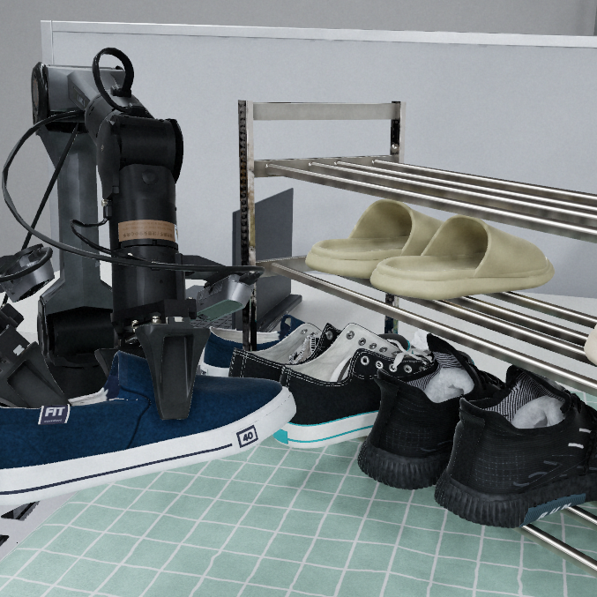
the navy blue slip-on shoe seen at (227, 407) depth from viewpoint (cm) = 71.3
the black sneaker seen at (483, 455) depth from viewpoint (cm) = 72.3
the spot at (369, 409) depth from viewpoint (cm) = 89.1
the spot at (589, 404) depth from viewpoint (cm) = 120.9
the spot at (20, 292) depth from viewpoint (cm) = 73.3
